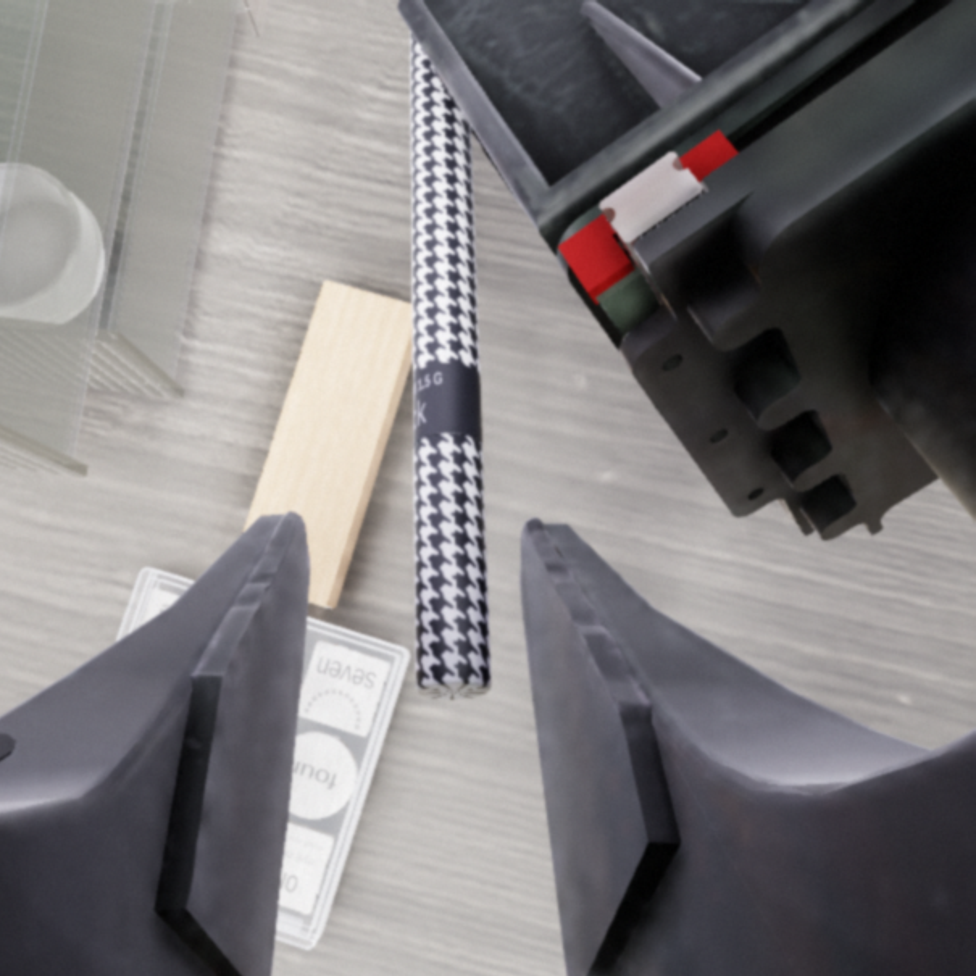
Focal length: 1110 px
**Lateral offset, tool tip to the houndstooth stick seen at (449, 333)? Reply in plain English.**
Lining my fingers up with the houndstooth stick seen at (449, 333) takes a sideways move of 0.5 centimeters to the right.

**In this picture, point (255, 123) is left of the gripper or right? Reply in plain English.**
Compared with the jaws, point (255, 123) is off to the left.

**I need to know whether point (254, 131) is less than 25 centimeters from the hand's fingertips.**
Yes.

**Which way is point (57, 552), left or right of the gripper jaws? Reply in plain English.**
The lateral correction needed for point (57, 552) is to the left.

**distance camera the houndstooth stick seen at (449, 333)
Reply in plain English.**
The houndstooth stick seen at (449, 333) sits 15.8 centimeters from the camera.

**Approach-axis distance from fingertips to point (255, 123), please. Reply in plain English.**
The remaining forward travel before the fingers are even with point (255, 123) is 16.2 centimeters.

